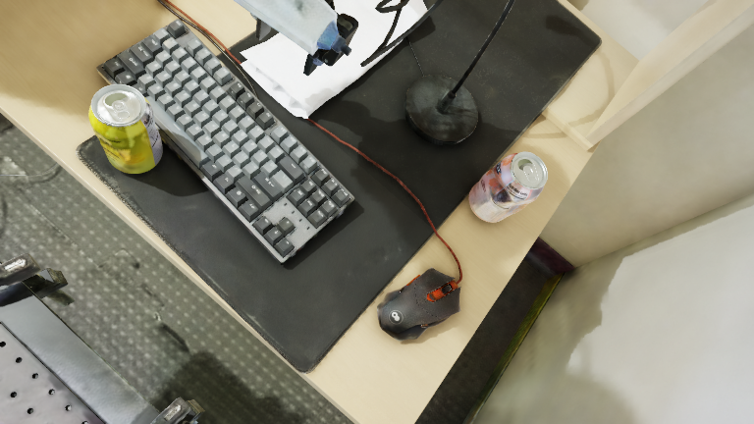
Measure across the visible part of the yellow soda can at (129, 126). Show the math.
Real span: about 6.8 cm
Edges: (100, 141), (154, 115)
Apparent span = sqrt((154 - 100)^2 + (141 - 115)^2) = 60 px
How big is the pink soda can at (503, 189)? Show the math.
Real span: about 12.4 cm
Edges: (473, 211), (543, 161)
Apparent span = sqrt((543 - 473)^2 + (211 - 161)^2) = 86 px
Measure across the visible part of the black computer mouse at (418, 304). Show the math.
Real span: about 6.2 cm
Edges: (406, 284), (432, 326)
Apparent span = sqrt((432 - 406)^2 + (326 - 284)^2) = 49 px
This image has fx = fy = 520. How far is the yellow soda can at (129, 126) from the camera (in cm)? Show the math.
Distance = focal length * real span / apparent span = 520 * 6.8 / 60 = 58.9 cm
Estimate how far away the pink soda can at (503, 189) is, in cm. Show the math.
Distance = focal length * real span / apparent span = 520 * 12.4 / 86 = 75.0 cm
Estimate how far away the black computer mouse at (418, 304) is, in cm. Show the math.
Distance = focal length * real span / apparent span = 520 * 6.2 / 49 = 65.8 cm
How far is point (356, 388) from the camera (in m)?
0.64
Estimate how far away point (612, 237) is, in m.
1.40
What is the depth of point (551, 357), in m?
1.29
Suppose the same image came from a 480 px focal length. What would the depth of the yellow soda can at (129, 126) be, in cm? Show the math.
Distance = focal length * real span / apparent span = 480 * 6.8 / 60 = 54.4 cm
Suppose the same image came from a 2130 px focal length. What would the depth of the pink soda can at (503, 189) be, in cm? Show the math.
Distance = focal length * real span / apparent span = 2130 * 12.4 / 86 = 307.1 cm
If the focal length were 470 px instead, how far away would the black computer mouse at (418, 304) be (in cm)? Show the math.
Distance = focal length * real span / apparent span = 470 * 6.2 / 49 = 59.5 cm
